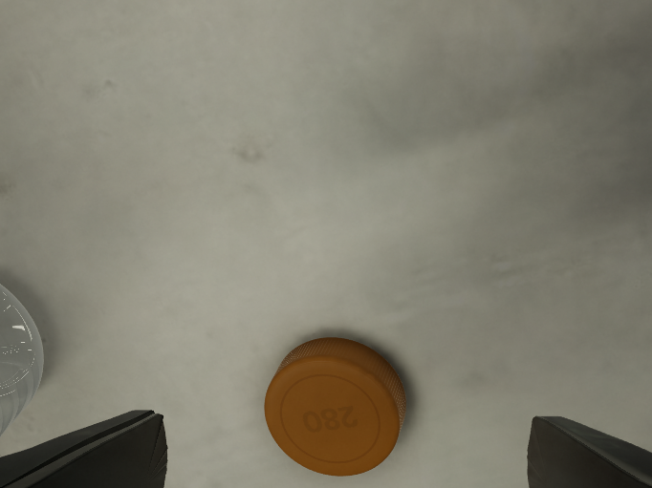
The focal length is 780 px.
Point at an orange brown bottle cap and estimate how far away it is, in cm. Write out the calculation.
Location: (337, 427)
Edges: (274, 376), (397, 437)
Apparent size = √((397 - 274)² + (437 - 376)²) = 137 px
True size ≈ 3.8 cm
Depth = focal length · true size / apparent size = 780 · 3.8 / 137 = 21.6 cm
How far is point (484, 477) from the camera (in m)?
0.229
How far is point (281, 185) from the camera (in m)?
0.211
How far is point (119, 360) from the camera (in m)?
0.241
